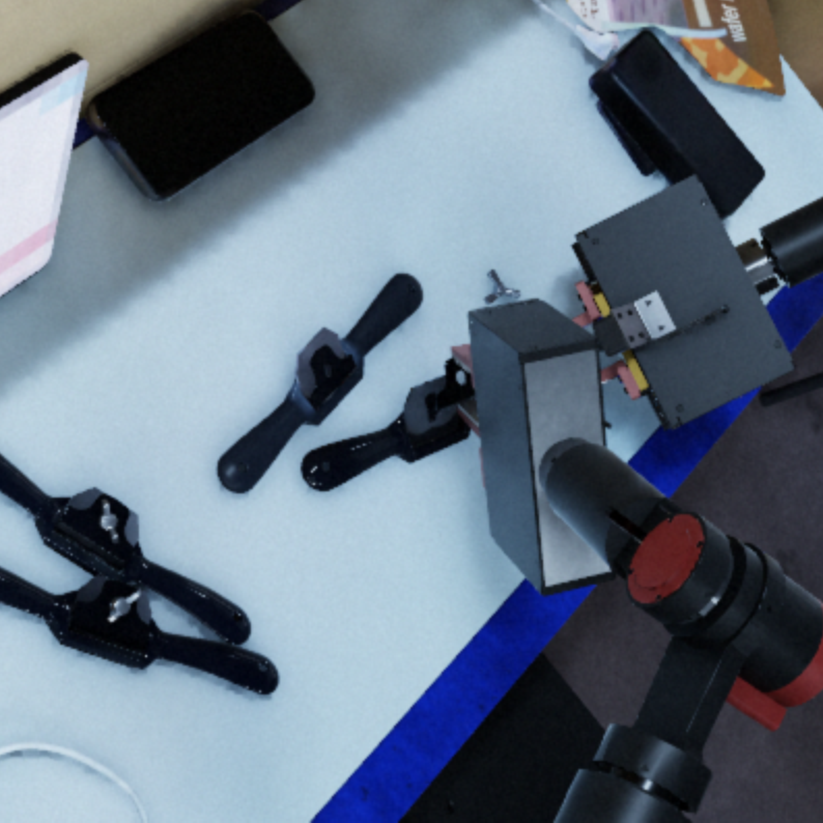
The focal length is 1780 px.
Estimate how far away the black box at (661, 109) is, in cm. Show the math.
Physical size ≈ 16.2 cm
Edges: (601, 35), (740, 205)
Size in pixels = sqrt((740 - 601)^2 + (205 - 35)^2) = 220 px
Distance = focal length * physical size / size in pixels = 1780 * 16.2 / 220 = 131.1 cm
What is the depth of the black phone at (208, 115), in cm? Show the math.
Physical size ≈ 7.6 cm
Edges: (167, 53), (234, 155)
Size in pixels = sqrt((234 - 167)^2 + (155 - 53)^2) = 122 px
Distance = focal length * physical size / size in pixels = 1780 * 7.6 / 122 = 110.9 cm
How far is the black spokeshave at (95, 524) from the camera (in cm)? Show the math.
Physical size ≈ 4.1 cm
Edges: (72, 561), (112, 497)
Size in pixels = sqrt((112 - 72)^2 + (561 - 497)^2) = 75 px
Distance = focal length * physical size / size in pixels = 1780 * 4.1 / 75 = 97.3 cm
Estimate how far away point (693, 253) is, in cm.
113.3
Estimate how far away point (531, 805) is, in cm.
159.8
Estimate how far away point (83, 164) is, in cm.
106.1
